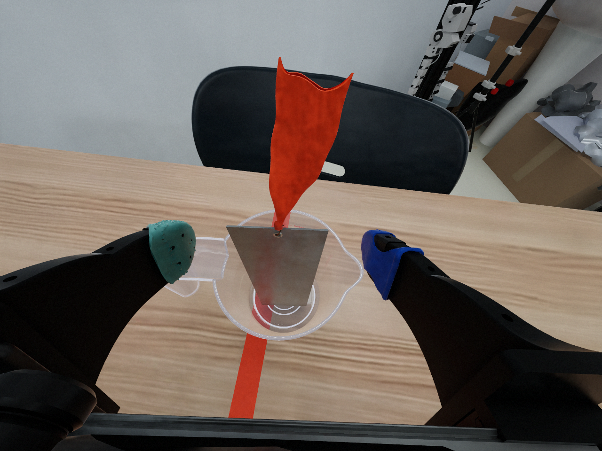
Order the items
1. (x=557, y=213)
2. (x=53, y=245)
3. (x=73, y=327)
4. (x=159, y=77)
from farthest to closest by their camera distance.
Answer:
(x=159, y=77) → (x=557, y=213) → (x=53, y=245) → (x=73, y=327)

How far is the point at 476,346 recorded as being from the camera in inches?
2.67

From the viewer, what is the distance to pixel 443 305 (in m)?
0.079

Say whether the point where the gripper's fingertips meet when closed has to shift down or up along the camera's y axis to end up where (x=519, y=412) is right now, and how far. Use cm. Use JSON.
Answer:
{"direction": "down", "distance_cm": 4.0}

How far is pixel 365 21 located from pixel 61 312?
130.7 centimetres

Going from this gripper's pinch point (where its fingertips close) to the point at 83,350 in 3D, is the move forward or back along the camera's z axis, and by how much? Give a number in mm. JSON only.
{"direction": "back", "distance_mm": 44}

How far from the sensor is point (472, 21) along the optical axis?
124.6 cm

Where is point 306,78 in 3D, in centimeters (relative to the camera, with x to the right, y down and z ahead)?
(0.1, -3.4, 5.1)

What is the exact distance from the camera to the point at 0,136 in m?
0.679

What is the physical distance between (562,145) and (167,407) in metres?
1.670

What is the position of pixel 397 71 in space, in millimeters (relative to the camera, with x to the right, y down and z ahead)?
(542, -867, 1257)

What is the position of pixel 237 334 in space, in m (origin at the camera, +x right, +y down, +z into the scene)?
(-0.059, 0.102, 0.208)

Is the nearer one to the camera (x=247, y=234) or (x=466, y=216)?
(x=247, y=234)

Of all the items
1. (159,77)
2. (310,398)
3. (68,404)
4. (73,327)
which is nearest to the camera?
(68,404)

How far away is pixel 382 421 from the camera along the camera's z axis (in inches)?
7.09

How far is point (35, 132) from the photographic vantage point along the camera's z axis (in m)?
0.711

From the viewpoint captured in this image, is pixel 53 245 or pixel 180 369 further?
pixel 53 245

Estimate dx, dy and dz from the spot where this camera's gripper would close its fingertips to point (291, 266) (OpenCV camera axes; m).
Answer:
(0.005, 0.020, 0.011)

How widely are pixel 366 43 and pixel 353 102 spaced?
3.150ft

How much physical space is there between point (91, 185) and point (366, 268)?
14.13 inches

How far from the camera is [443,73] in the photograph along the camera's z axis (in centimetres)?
116.5

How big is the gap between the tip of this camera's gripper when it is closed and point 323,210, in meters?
0.173

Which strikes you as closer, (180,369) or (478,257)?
(180,369)

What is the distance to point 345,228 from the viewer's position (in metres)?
0.273

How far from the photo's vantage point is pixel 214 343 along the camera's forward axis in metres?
0.203

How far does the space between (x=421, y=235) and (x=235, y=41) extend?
0.914 meters

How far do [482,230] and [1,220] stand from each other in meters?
0.574
